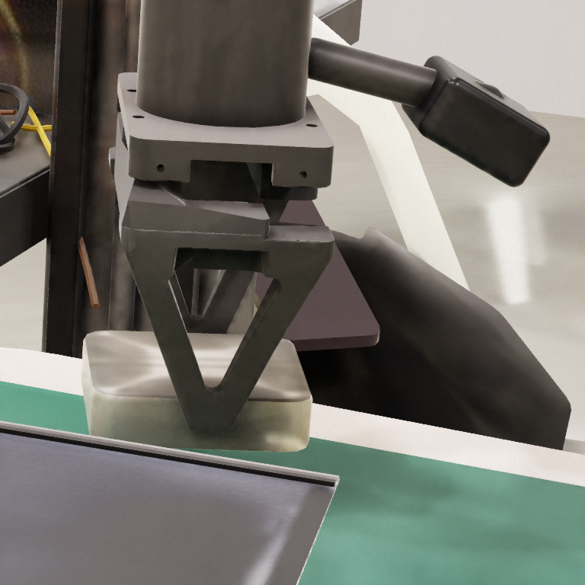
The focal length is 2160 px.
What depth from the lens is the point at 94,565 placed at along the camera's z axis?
35.6cm

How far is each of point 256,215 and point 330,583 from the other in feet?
0.396

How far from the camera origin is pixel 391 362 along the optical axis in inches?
60.86

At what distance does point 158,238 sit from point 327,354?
0.854 m

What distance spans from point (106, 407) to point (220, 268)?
6.5 cm

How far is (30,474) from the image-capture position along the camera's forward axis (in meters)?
0.391

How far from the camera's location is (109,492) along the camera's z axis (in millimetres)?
387

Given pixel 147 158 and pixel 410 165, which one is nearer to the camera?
pixel 147 158

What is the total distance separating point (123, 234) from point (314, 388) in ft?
2.735

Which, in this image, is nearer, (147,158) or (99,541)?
(99,541)

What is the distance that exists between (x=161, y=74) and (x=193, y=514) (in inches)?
13.33

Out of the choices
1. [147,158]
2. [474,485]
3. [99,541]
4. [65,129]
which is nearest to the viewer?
[99,541]

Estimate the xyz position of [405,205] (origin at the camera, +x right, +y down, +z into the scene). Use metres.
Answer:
(0.092, -0.071, 1.764)

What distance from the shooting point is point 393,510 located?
75.6 cm

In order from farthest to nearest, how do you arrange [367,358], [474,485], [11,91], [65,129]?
[367,358], [11,91], [65,129], [474,485]

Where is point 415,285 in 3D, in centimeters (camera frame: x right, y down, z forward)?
(9.3, -0.5, 162.4)

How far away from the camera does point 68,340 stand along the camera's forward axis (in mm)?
1216

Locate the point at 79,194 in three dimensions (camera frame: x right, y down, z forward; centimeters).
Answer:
(-11.8, -5.4, 119.3)

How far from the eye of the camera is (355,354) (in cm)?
153.3

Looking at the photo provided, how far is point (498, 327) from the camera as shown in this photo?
1.684m

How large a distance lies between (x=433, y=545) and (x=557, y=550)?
0.043 m

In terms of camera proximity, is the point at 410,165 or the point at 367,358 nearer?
the point at 367,358

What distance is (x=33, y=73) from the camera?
136.0cm
